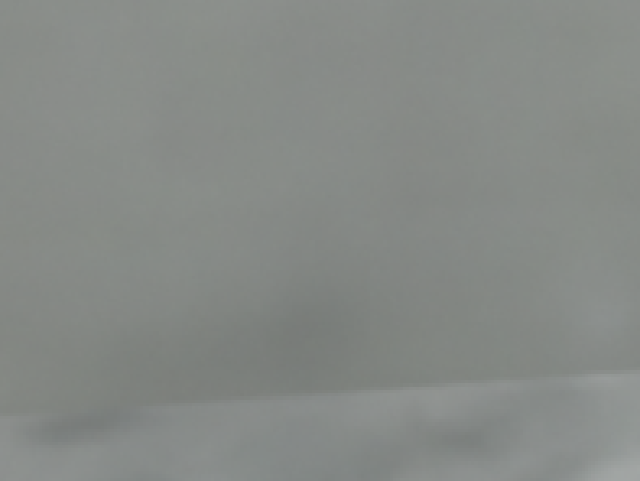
The depth of the point at <196, 60> is 28.9 inches.
The point at <141, 60> lies at roughly 28.9 inches from the camera.
Going straight from the point at <498, 144> to the point at <99, 333> covers 1.6 inches.
From the viewpoint of this photo, the point at <436, 196> is 29.4 inches away.
Judging by eye, the point at <99, 333> is 29.7 inches from the camera.
In this image, the depth of the point at <498, 144> is roughly 29.3 inches.
